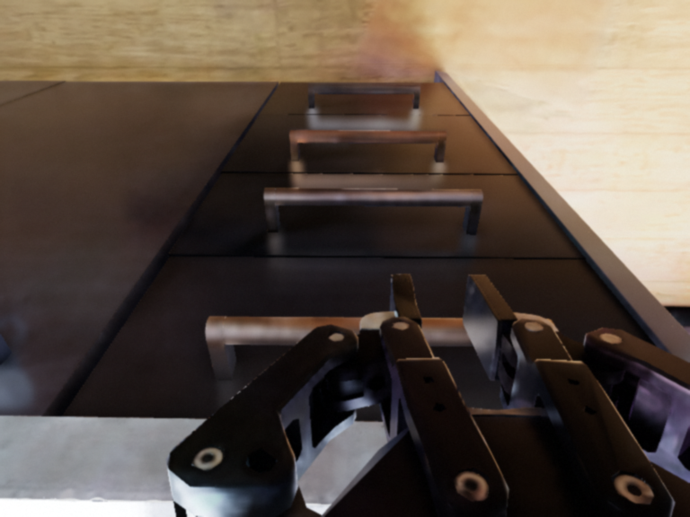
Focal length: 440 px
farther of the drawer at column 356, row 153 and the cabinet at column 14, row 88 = the cabinet
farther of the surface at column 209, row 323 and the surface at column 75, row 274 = the surface at column 75, row 274
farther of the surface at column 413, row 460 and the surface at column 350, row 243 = the surface at column 350, row 243
